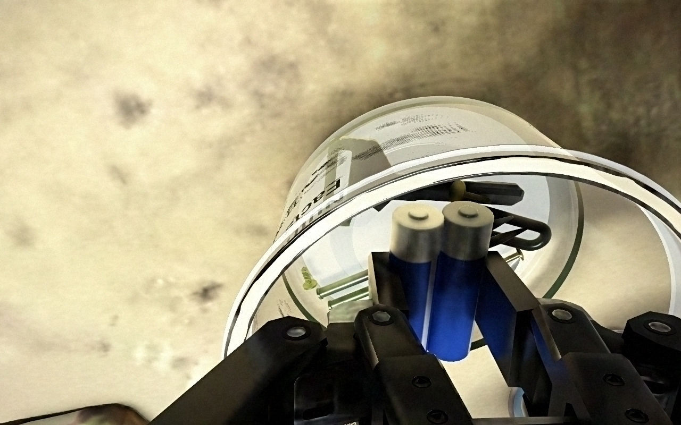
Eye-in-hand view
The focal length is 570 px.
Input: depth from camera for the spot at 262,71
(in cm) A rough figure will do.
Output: 16 cm
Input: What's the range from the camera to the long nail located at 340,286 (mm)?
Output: 195 mm
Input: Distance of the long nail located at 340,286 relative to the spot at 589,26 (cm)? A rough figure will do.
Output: 11 cm
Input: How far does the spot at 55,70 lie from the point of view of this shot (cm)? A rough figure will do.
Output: 16 cm
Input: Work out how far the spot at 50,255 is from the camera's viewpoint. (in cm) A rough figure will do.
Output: 19 cm
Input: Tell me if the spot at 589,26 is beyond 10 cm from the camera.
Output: yes
